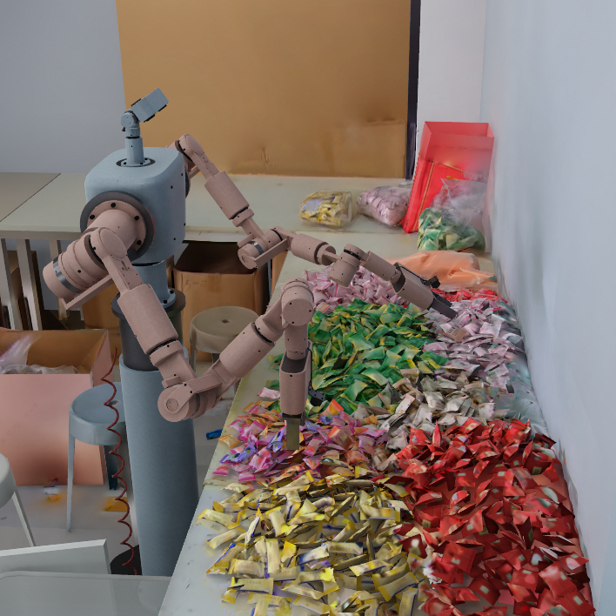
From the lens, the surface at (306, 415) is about 2.12 metres away.
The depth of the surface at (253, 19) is 3.76 metres.
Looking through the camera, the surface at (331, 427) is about 2.07 metres away.
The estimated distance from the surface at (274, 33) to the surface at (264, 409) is 2.16 metres.
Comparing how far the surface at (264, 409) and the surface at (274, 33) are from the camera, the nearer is the surface at (264, 409).
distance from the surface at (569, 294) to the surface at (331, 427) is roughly 0.65 metres
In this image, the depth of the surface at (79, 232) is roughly 3.48 metres.
